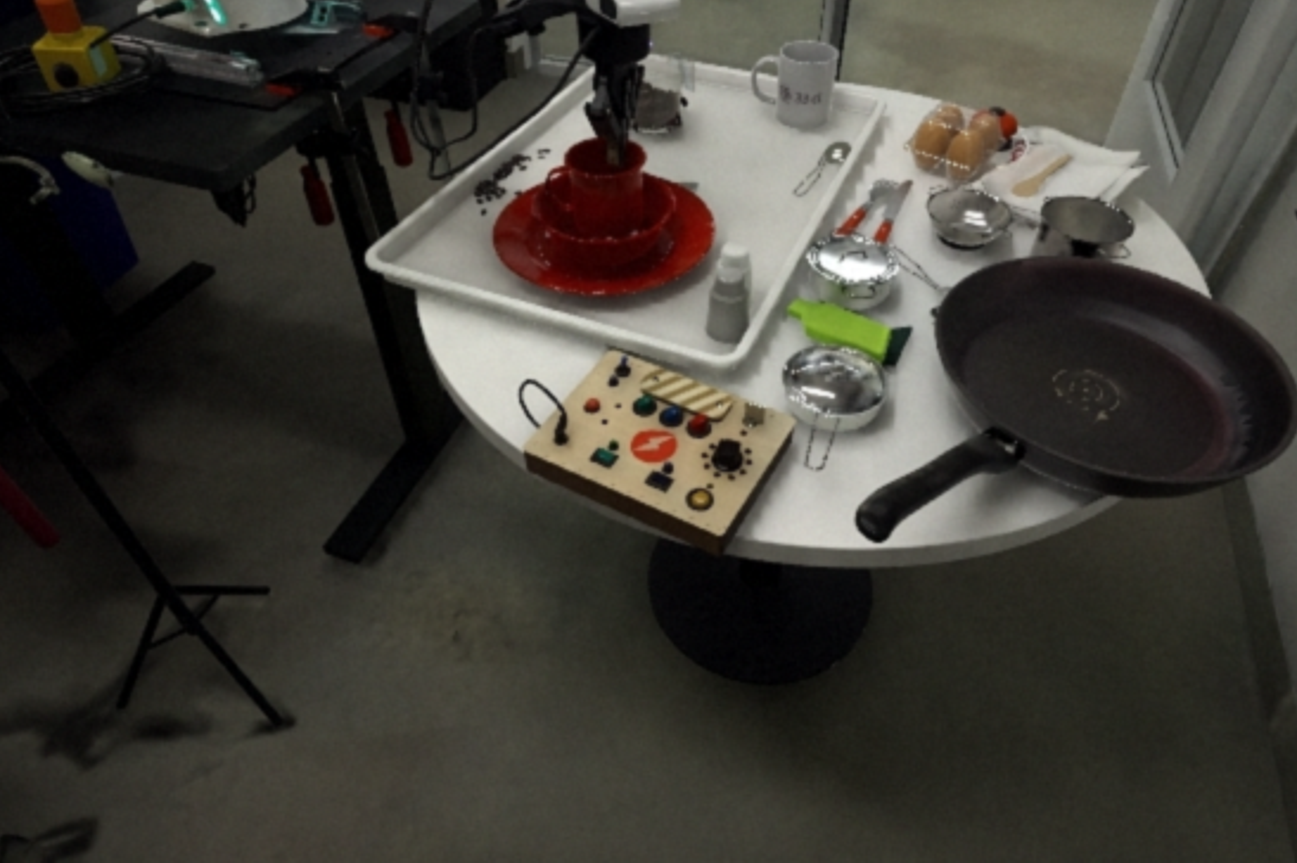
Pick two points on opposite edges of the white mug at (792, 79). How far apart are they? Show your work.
Physical size ~ 12.0 cm
Opposite edges: (786, 125), (798, 40)
Apparent size = sqrt((798 - 786)**2 + (125 - 40)**2) = 86 px
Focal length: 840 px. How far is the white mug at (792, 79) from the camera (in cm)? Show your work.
Depth = focal length * physical size / apparent size = 840 * 12.0 / 86 = 117.2 cm
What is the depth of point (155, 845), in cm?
119.6
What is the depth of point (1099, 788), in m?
1.255
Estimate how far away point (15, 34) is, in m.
1.244
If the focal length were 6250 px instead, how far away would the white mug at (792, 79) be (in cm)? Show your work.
Depth = focal length * physical size / apparent size = 6250 * 12.0 / 86 = 872.1 cm
